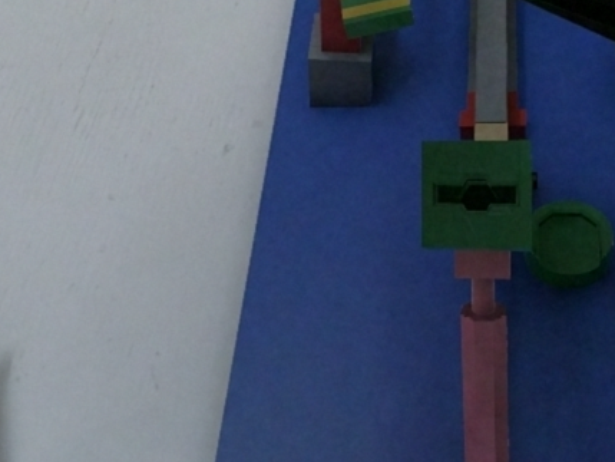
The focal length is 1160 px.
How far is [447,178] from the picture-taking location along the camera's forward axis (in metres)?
0.262

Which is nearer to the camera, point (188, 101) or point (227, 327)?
point (227, 327)

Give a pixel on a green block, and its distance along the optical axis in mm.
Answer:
(492, 171), 260 mm

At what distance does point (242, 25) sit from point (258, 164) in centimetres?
9.1

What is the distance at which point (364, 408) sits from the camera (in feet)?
1.333

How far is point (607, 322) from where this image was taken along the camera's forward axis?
41.5 cm

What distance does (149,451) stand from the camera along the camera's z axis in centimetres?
42.1

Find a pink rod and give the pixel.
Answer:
[478, 312]

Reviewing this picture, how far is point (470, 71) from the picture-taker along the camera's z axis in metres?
0.492

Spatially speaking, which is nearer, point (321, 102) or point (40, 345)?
point (40, 345)

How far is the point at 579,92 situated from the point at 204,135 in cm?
16.2

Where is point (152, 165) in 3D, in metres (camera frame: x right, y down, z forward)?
(-0.068, -0.029, 0.506)

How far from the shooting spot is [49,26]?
0.575 meters

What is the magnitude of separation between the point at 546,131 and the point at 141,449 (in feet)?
0.665

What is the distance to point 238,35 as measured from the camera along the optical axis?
551mm

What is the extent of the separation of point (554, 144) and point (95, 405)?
0.206 meters

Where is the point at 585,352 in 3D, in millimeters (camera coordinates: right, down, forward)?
(95, 41, 408)

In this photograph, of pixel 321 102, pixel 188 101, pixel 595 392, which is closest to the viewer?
pixel 595 392

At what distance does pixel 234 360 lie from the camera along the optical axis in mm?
425
